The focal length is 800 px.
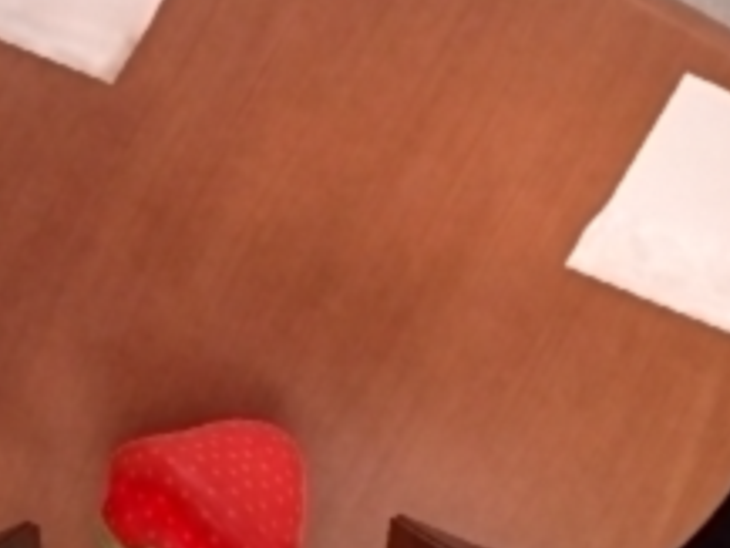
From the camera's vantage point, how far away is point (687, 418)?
0.646 ft

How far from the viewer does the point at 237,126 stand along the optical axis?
161 mm

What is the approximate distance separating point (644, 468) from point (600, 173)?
68mm

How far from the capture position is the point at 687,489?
20.1cm

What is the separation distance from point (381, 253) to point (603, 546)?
3.34 inches

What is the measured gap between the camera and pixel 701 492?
0.663ft

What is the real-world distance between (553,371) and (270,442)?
0.066 meters

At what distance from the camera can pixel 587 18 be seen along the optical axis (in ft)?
0.557

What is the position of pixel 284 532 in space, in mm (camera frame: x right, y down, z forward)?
(-15, 45, 150)

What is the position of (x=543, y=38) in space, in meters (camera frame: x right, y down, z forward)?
(0.037, -0.050, 0.169)

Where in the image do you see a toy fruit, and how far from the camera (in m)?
(166, 492), 0.144 m

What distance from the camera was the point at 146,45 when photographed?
0.153 m

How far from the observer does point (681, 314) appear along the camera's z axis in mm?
190

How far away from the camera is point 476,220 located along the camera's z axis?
0.176 metres
